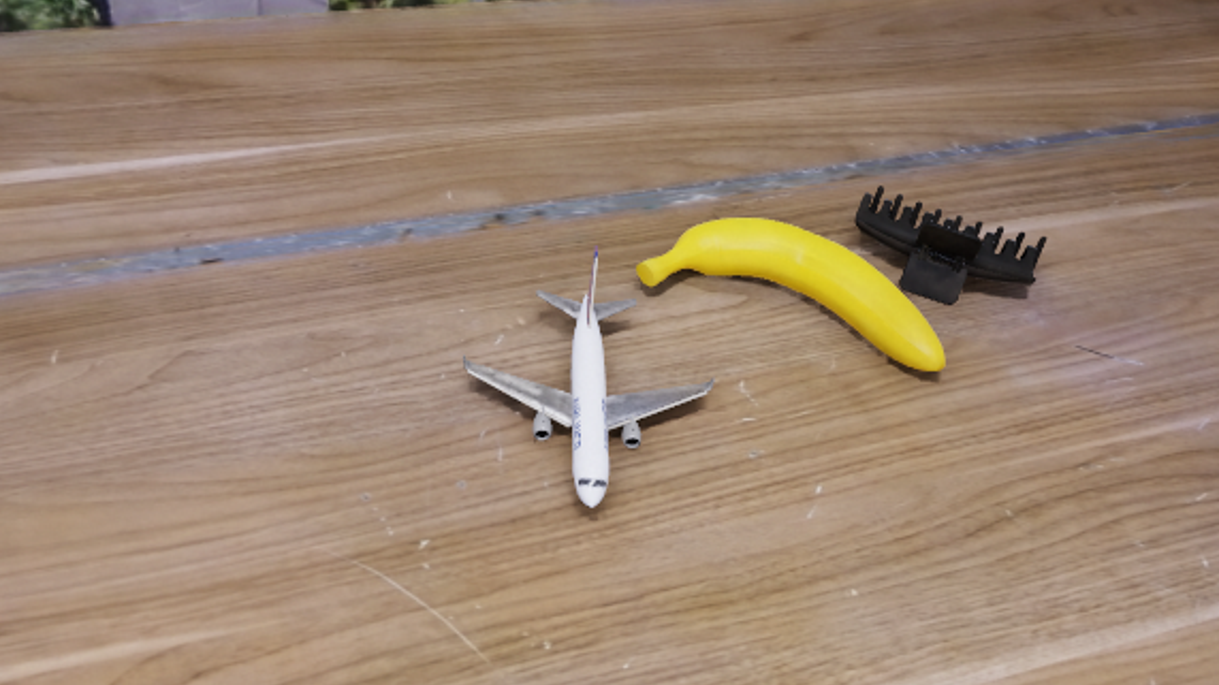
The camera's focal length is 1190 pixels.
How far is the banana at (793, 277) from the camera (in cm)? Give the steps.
Physical span ≈ 14.3 cm
Edge pixels: (677, 241), (926, 319)
Span in pixels = sqrt((926 - 677)^2 + (319 - 241)^2) = 261 px
Depth = focal length * physical span / span in pixels = 1190 * 14.3 / 261 = 65.2 cm
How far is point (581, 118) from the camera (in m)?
0.812
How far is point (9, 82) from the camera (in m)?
0.772
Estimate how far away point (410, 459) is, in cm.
56.9
